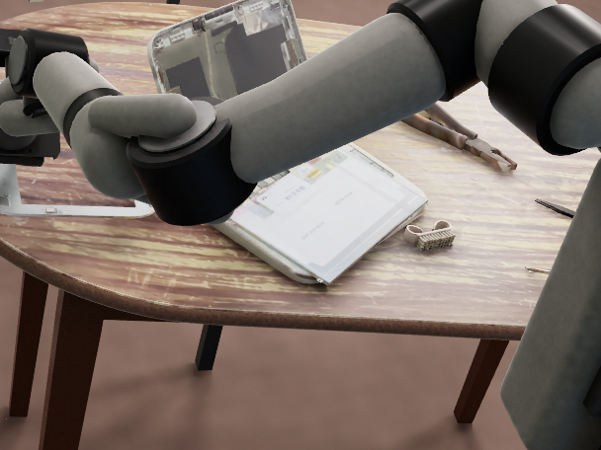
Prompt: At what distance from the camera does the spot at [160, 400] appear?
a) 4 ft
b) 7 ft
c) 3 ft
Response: b)

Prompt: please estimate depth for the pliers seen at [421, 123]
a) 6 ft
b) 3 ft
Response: a)

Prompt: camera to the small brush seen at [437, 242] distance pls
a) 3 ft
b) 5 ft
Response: b)

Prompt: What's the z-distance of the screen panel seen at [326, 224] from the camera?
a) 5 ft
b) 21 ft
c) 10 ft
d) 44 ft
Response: a)

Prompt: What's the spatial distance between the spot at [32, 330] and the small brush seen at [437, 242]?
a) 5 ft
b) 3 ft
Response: b)

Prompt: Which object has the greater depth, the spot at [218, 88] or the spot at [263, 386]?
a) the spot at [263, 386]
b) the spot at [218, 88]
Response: a)

